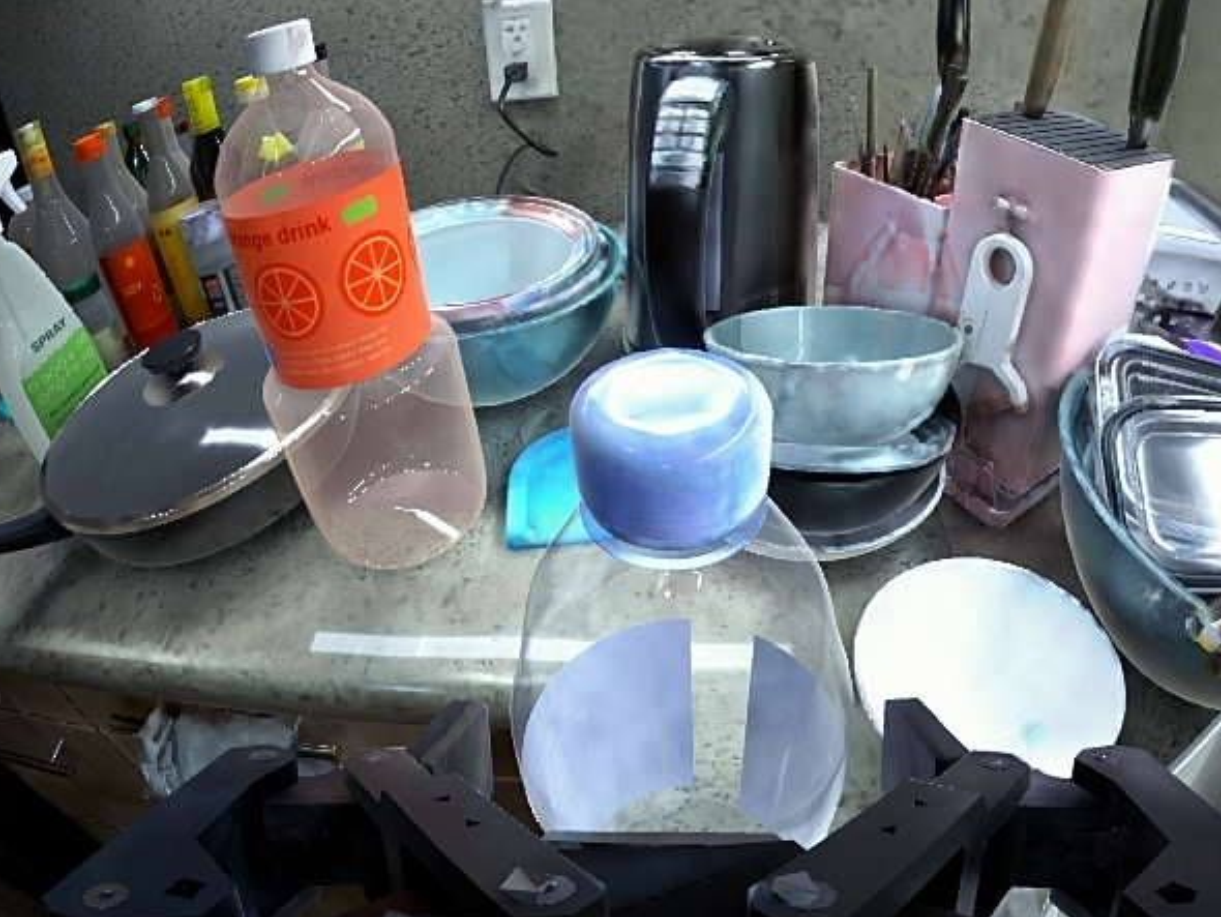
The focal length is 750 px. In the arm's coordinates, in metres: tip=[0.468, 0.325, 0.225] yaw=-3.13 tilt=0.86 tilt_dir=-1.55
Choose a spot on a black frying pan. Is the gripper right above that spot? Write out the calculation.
Black frying pan: pixel (222, 518)
Spot straight below the gripper: (693, 914)
Error right in the picture ≈ -0.297 m
Error up in the picture ≈ 0.207 m
Picture right, in the arm's axes = (cos(yaw), sin(yaw)) = (cos(-3.13), sin(-3.13)) = (-1.000, -0.012)
Picture up, in the arm's axes = (-sin(yaw), cos(yaw)) = (0.012, -1.000)
Move = error right × picture right + error up × picture up = -0.297 × (-1.000, -0.012) + 0.207 × (0.012, -1.000) = (0.299, -0.203) m
Goal = tip + move = (0.468, 0.325) + (0.299, -0.203) = (0.767, 0.122) m
Distance to move = √(0.299² + (-0.203)²) = 0.361 m
Lined up (within 0.02 m)? 0.361 ≥ 0.02, so no
